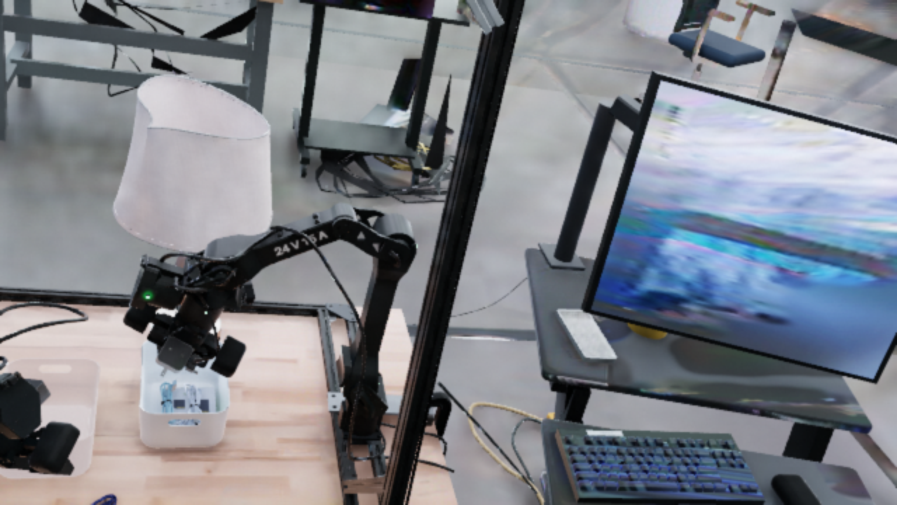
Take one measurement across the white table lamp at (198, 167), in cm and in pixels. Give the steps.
Physical size ≈ 22.7 cm
Endpoints: (129, 153), (270, 183)
Size in the image = √((270 - 129)² + (183 - 153)²) = 144 px
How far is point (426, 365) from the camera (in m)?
1.025
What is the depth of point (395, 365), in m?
1.758
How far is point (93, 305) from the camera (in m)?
1.728
